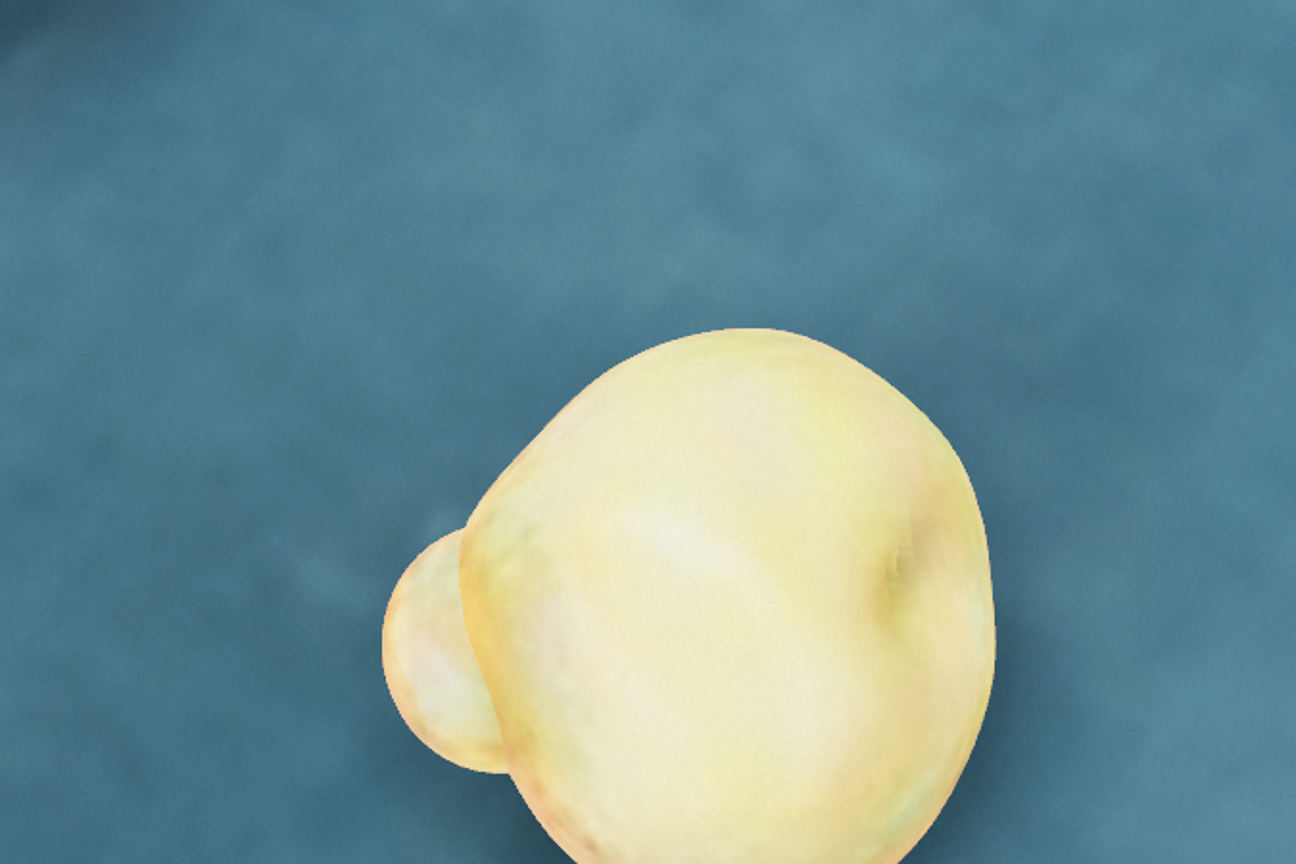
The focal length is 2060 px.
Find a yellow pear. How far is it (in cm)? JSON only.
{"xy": [709, 730], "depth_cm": 23.9}
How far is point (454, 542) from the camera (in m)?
0.264
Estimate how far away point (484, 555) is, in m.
0.253
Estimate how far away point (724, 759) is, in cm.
24.0
